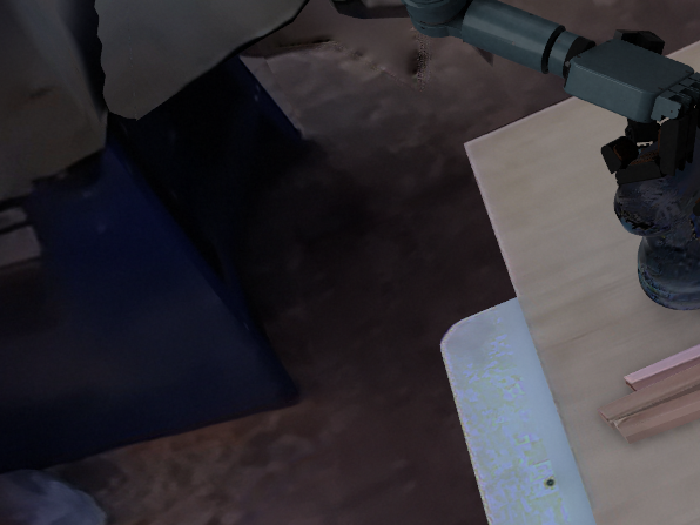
Between the surface at (645, 383) and the surface at (547, 126), the more distant from the lens is the surface at (547, 126).
Between the surface at (498, 45) and the surface at (526, 241), the more distant from the lens is the surface at (526, 241).
The distance from the camera to the surface at (650, 372) is 5 ft.
From the lens, the surface at (466, 35) is about 5 ft away.
